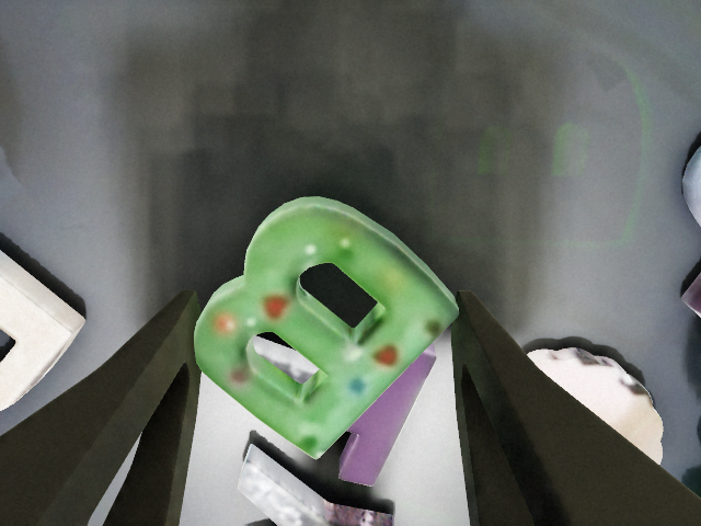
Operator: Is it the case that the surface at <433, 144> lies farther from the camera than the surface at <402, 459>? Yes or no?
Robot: No
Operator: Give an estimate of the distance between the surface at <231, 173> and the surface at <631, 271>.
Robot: distance from the surface at <231, 173> to the surface at <631, 271> is roughly 103 millimeters
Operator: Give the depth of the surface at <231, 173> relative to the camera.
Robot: The surface at <231, 173> has a depth from the camera of 167 millimeters.
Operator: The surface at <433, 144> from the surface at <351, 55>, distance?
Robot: The Euclidean distance from the surface at <433, 144> to the surface at <351, 55> measures 28 millimeters.
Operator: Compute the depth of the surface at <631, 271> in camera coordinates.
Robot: Relative to the camera, the surface at <631, 271> sits at a depth of 174 millimeters.
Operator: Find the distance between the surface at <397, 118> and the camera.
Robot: From the lens, the surface at <397, 118> is about 163 millimeters away.
